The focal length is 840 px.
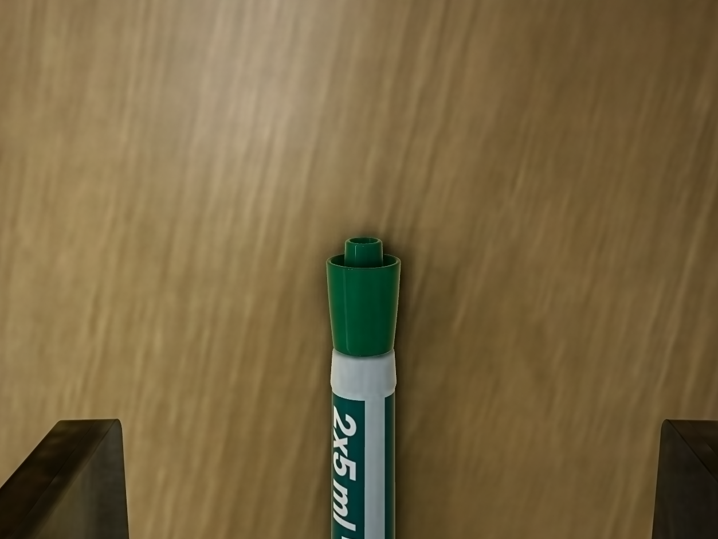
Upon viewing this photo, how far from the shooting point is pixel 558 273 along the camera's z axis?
0.223 metres

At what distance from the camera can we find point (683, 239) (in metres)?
0.222

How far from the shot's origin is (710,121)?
0.214m

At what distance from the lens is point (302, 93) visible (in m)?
0.212

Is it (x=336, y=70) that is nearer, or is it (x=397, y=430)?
(x=336, y=70)

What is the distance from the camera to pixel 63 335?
22.6 cm

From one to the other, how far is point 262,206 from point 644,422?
0.121 m

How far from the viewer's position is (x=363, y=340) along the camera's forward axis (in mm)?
209

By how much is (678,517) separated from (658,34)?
14.5 cm

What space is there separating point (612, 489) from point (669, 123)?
103 mm

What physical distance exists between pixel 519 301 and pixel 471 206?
29 millimetres

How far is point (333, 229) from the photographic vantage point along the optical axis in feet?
0.722

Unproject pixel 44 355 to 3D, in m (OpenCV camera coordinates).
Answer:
(-0.085, 0.023, 0.227)

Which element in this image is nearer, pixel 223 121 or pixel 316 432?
pixel 223 121

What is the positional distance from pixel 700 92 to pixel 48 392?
189 millimetres

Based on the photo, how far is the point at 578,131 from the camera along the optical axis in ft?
0.704

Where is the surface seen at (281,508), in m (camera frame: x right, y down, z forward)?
(-0.022, 0.068, 0.239)

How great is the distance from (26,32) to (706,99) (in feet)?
0.561

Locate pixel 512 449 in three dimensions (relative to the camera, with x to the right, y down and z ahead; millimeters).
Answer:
(43, 50, 235)

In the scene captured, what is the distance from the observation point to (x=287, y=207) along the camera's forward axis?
21.8cm

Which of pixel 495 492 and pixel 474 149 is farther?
pixel 495 492
